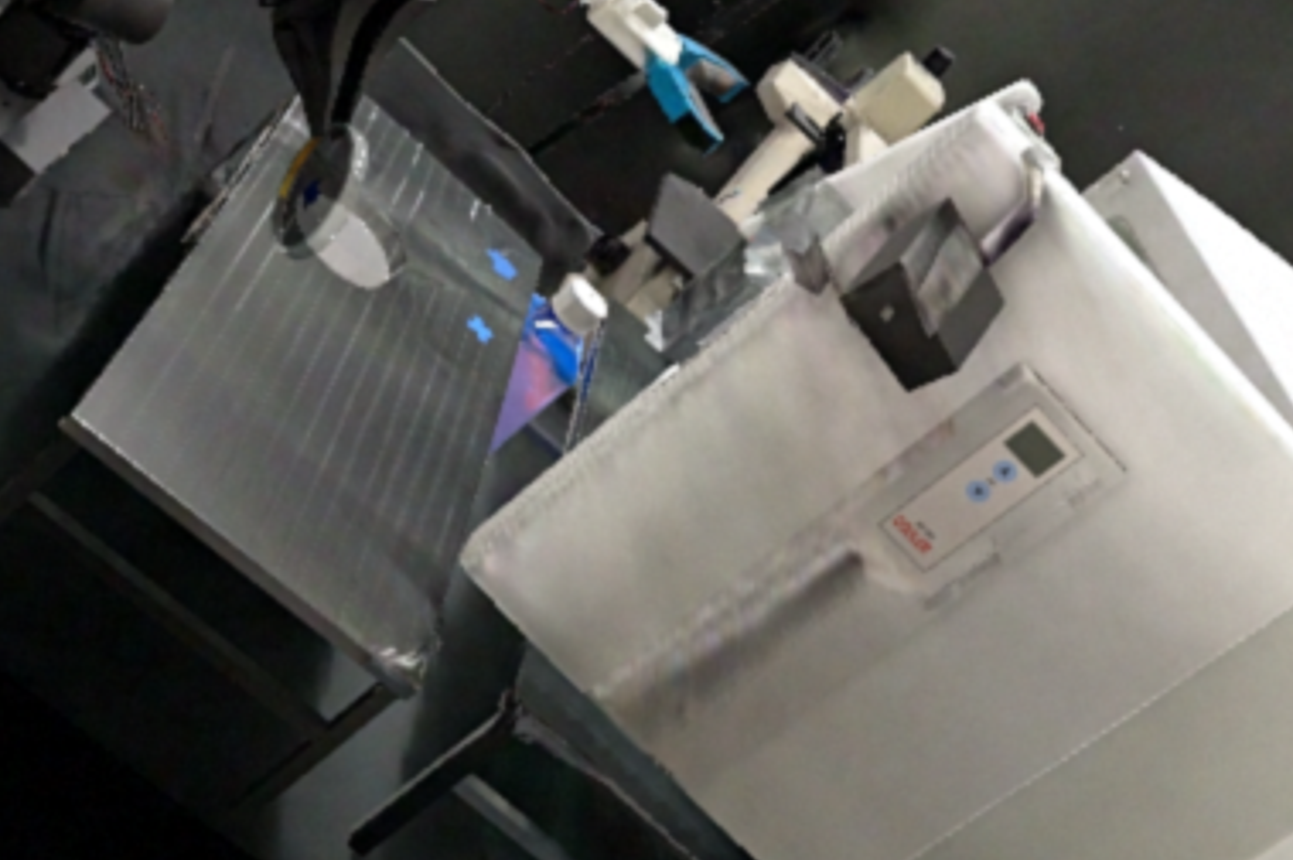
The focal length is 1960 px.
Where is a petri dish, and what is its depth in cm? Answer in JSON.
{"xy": [305, 220], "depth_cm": 126.2}
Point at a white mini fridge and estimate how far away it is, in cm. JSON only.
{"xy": [905, 674], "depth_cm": 118.5}
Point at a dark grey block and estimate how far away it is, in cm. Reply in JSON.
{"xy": [902, 336], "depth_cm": 104.5}
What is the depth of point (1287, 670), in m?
1.241
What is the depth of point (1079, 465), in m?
1.122
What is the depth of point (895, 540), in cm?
115.3
